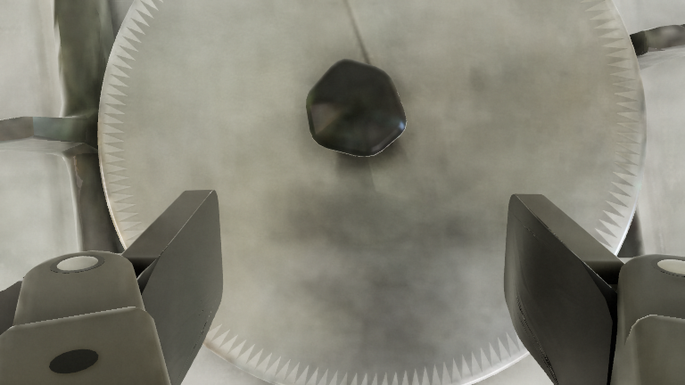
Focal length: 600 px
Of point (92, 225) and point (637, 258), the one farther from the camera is point (92, 225).
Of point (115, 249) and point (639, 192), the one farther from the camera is point (115, 249).
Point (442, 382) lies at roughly 0.16 m from the camera.
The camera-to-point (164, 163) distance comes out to 0.17 m.
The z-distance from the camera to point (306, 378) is 0.16 m.
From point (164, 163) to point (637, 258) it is 0.13 m.
